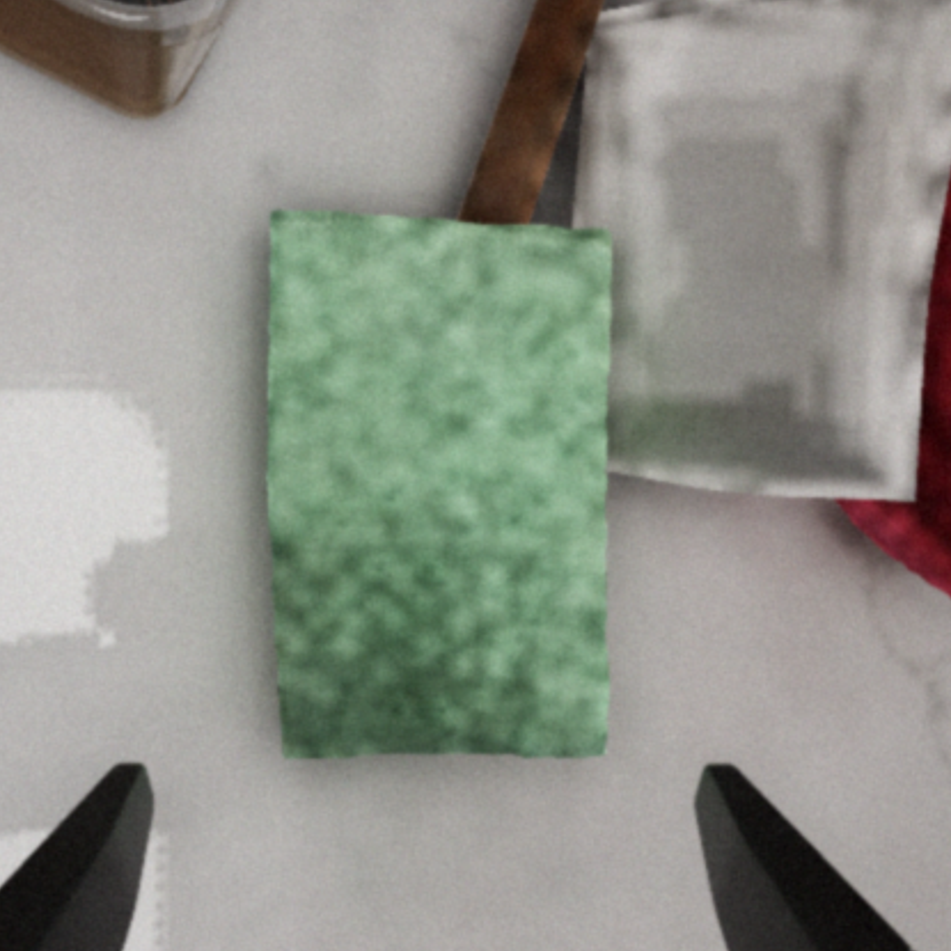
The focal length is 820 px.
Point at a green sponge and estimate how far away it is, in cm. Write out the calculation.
Pixel: (450, 464)
Endpoints: (436, 753), (439, 217)
Size in the image = √((439 − 436)² + (753 − 217)²) = 536 px
True size ≈ 10.7 cm
Depth = focal length × true size ÷ size in the image = 820 × 10.7 ÷ 536 = 16.4 cm
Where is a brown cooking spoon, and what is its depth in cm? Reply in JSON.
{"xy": [560, 60], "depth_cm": 18.0}
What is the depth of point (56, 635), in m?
0.173
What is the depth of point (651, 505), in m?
0.208
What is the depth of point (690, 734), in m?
0.215
